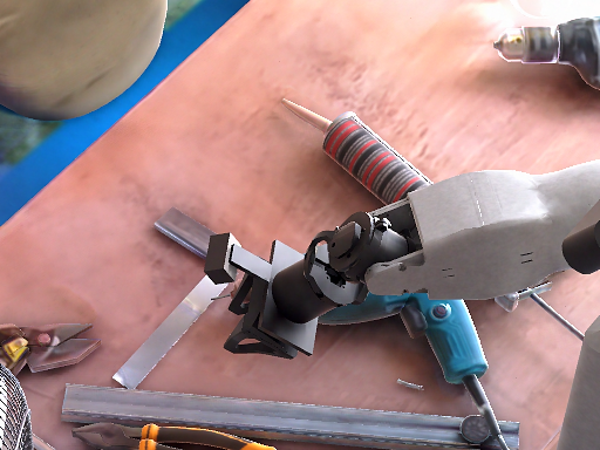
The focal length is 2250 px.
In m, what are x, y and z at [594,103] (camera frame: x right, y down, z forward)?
(0.332, -0.137, 2.531)

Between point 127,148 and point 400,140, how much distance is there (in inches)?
11.92

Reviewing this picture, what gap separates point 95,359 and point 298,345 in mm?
251

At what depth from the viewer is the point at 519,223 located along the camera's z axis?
2080 mm

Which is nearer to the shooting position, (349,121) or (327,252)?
(327,252)

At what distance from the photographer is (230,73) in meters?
2.543

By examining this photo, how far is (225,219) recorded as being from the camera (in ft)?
7.973

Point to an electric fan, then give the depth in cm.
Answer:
(26, 444), 177.7 cm

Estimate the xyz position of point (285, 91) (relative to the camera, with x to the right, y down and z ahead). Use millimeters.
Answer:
(-16, -150, 2530)

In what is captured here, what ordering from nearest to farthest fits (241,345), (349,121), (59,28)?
(241,345) < (349,121) < (59,28)

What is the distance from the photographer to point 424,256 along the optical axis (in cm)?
208.2

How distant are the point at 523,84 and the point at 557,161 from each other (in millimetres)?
111

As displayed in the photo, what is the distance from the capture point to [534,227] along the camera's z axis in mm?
2086

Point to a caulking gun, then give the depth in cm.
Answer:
(377, 177), 241.1 cm

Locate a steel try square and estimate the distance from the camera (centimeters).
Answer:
(177,322), 235.2 centimeters

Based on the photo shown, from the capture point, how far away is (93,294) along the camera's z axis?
2.372 m

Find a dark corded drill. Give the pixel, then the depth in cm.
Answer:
[527, 46], 251.1 cm

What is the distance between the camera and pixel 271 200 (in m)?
2.445

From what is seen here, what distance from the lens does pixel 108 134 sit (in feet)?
8.173

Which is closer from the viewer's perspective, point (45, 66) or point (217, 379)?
point (217, 379)

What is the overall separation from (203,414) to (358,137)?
36.0 cm
